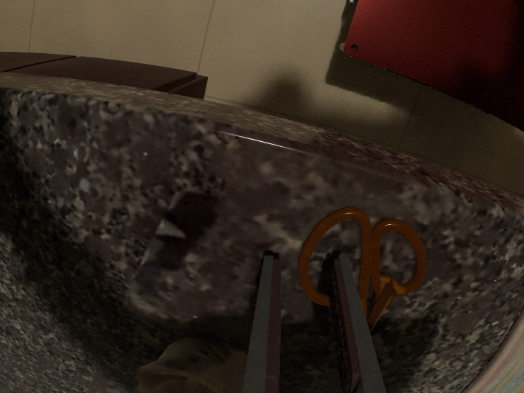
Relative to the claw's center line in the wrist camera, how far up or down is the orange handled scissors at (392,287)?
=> Down: 1.2 cm
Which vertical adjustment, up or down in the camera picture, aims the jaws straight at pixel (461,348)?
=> Down
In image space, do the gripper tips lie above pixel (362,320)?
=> Yes
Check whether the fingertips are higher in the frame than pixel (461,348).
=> Yes
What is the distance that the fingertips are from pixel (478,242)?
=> 8.3 cm
